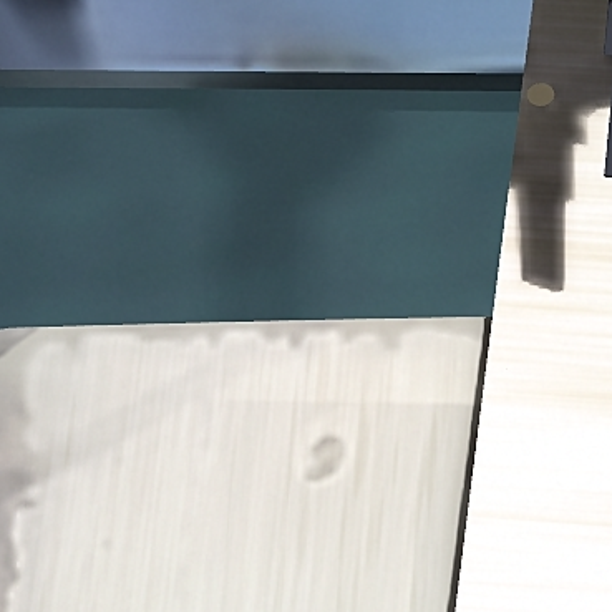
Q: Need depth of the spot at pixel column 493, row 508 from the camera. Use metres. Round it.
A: 1.3
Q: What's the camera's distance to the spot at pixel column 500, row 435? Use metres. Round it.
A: 1.4
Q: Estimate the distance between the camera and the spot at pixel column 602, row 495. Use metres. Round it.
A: 1.3
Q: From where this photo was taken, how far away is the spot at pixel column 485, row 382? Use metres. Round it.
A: 1.4
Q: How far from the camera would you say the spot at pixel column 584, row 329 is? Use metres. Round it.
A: 1.4
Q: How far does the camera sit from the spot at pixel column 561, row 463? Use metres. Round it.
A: 1.3
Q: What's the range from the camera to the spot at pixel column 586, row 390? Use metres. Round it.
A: 1.4
